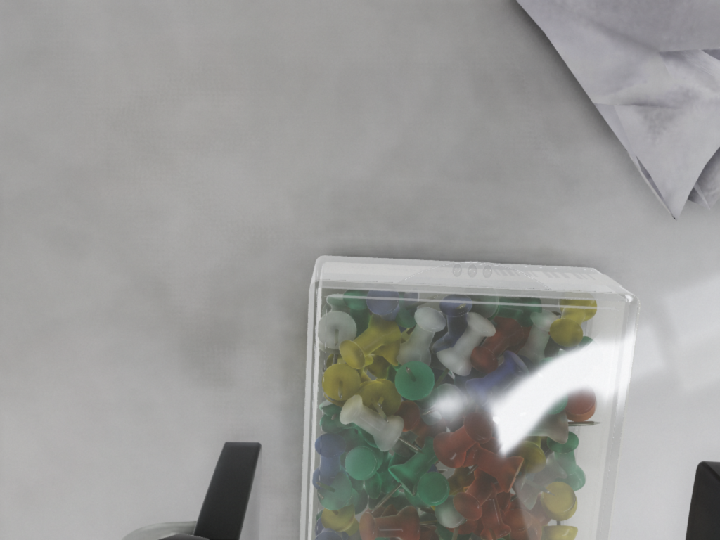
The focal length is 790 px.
| estimated depth of point (671, 235) | 19 centimetres. |
| point (377, 36) depth estimate | 18 centimetres. |
| point (303, 225) depth value | 18 centimetres. |
| spatial distance point (303, 225) to point (377, 36) | 5 centimetres. |
| 3D dist point (112, 246) to point (517, 205) | 9 centimetres. |
| viewer distance to point (112, 246) | 19 centimetres. |
| distance from camera to point (517, 205) | 18 centimetres. |
